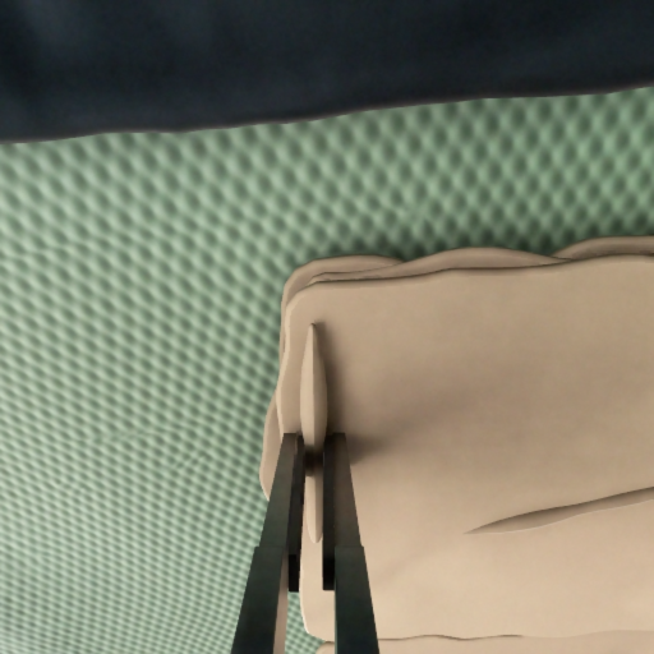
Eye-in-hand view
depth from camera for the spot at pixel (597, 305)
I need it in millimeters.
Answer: Looks like 110 millimeters.
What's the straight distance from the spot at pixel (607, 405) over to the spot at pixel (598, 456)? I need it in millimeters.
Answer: Estimated: 24 millimeters.
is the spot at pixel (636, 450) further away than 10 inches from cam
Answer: No.
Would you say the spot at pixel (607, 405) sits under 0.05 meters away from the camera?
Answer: No.
